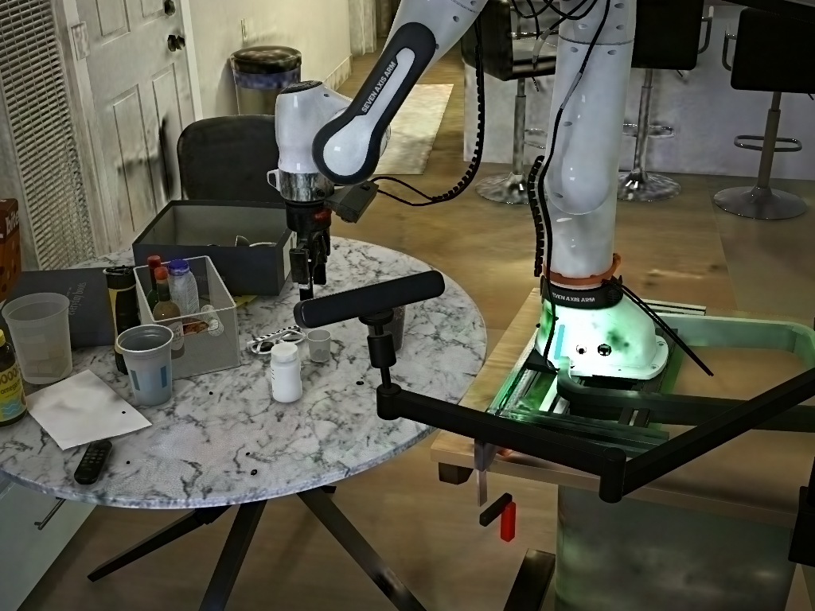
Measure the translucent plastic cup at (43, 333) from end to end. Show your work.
Physical span ~ 16.9 cm
Opposite edges: (31, 294), (59, 380)
Apparent span = sqrt((59 - 31)**2 + (380 - 294)**2) = 90 px
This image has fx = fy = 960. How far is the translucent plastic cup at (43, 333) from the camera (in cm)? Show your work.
Depth = focal length * physical span / apparent span = 960 * 16.9 / 90 = 180.3 cm
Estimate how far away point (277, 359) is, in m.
1.66
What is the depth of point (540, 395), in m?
1.59
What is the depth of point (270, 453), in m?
1.56
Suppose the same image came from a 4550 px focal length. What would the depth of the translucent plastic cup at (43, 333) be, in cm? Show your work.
Depth = focal length * physical span / apparent span = 4550 * 16.9 / 90 = 854.4 cm
